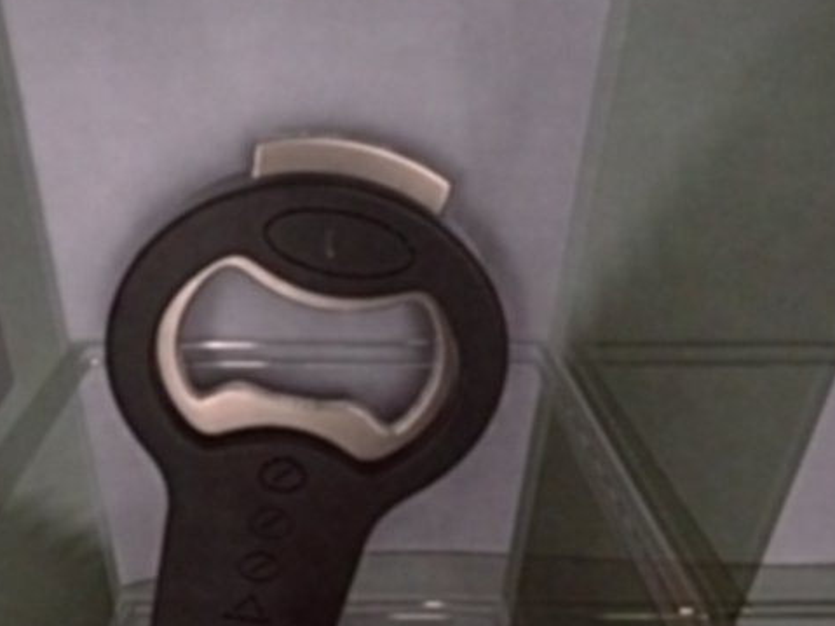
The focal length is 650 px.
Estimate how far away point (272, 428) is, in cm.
7.9
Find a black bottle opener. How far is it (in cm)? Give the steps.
Pixel: (241, 501)
Opposite edges: (106, 320), (391, 510)
Apparent span = √((391 - 106)² + (510 - 320)²) = 343 px
Physical span ≈ 4.1 cm
Depth = focal length × physical span / apparent span = 650 × 4.1 / 343 = 7.8 cm
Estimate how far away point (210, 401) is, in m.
0.078
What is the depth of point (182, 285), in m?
0.068
